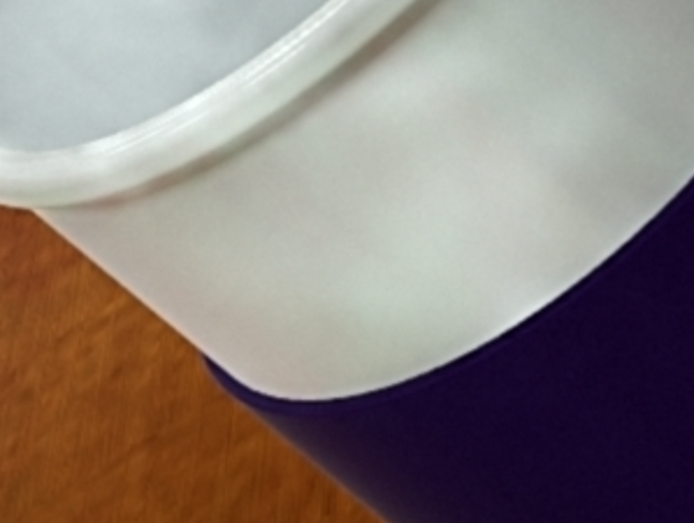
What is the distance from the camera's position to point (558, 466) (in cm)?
44.8

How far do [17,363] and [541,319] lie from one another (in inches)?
13.09

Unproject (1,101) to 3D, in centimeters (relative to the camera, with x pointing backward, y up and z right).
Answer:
(-47.1, 1.6, -3.4)

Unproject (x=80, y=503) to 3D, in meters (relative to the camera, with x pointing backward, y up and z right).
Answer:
(-0.714, -0.036, -0.040)

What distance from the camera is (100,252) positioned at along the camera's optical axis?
1.478 ft

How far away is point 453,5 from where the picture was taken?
0.420 metres

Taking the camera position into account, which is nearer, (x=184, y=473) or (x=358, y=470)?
(x=358, y=470)

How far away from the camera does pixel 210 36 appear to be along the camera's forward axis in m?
0.497

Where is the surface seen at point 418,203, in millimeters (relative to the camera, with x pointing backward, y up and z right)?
(-429, 5, 7)

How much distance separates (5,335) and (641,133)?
1.152ft

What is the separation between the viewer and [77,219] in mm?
445

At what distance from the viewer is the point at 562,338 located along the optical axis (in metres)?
0.438

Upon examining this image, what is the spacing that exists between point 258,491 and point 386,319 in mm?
244

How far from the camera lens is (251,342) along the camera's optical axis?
450 millimetres

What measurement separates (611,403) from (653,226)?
0.019m

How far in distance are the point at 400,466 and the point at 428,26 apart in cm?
5.4

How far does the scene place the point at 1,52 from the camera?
18.77 inches

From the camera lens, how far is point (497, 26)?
0.422 m

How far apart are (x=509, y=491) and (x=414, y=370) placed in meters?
0.017

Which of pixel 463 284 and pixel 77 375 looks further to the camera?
pixel 77 375
